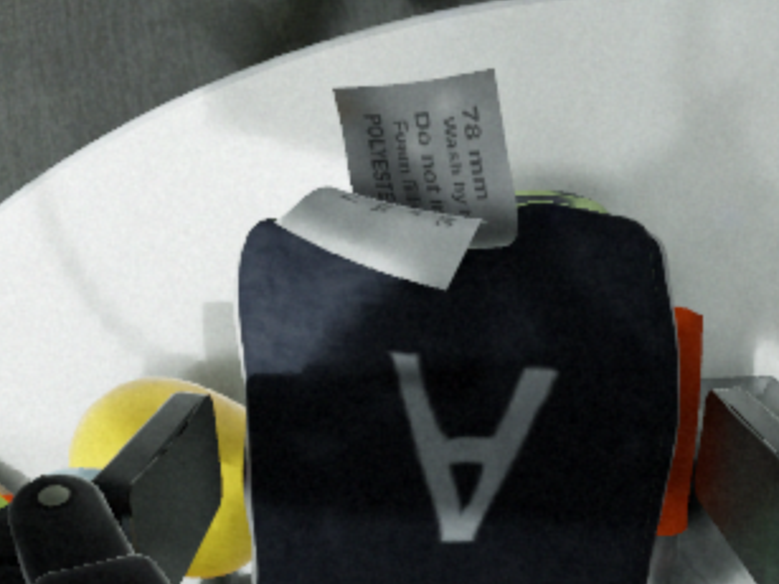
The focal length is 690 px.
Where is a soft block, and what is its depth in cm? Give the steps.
Pixel: (564, 384)
Edge pixels: (241, 358), (702, 336)
Apparent span = √((702 − 241)² + (358 − 336)²) = 462 px
Physical span ≈ 7.9 cm
Distance from the camera = focal length × physical span / apparent span = 690 × 7.9 / 462 = 11.8 cm
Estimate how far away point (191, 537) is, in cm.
9.6
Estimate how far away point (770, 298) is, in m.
0.189
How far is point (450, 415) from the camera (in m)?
0.109
